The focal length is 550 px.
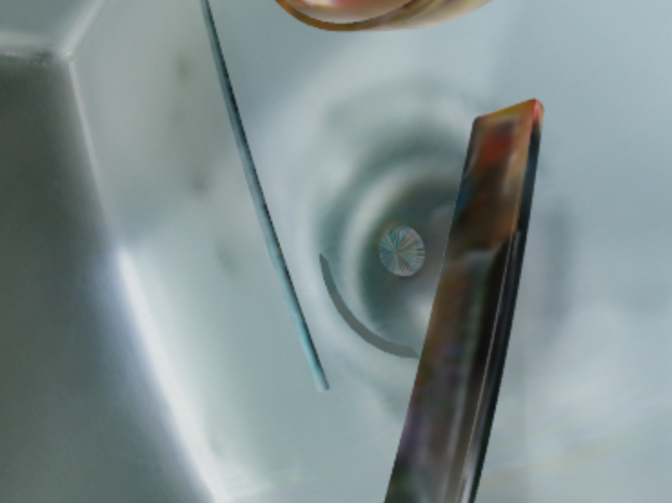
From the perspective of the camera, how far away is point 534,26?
150 mm

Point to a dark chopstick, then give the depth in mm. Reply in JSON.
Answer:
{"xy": [286, 287], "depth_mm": 225}

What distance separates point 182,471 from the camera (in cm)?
29.2

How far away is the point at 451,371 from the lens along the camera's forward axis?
82mm

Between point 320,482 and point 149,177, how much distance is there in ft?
0.596

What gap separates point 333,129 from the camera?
0.205 meters

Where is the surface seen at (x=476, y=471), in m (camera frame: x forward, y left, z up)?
(0.073, -0.019, -0.032)

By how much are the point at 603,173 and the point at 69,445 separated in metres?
0.277

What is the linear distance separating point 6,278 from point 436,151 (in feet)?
0.800

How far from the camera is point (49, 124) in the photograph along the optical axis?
0.327 meters

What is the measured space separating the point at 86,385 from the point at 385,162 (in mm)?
209

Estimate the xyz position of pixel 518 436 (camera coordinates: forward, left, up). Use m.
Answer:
(0.172, -0.059, -0.064)

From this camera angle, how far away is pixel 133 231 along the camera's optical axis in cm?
31.0

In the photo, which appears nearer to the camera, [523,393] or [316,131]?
[523,393]

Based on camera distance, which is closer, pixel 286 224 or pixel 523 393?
pixel 523 393

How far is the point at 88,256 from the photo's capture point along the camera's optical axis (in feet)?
1.025

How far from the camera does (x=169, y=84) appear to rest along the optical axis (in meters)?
0.273

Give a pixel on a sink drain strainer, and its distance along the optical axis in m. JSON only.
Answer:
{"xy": [405, 242], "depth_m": 0.186}
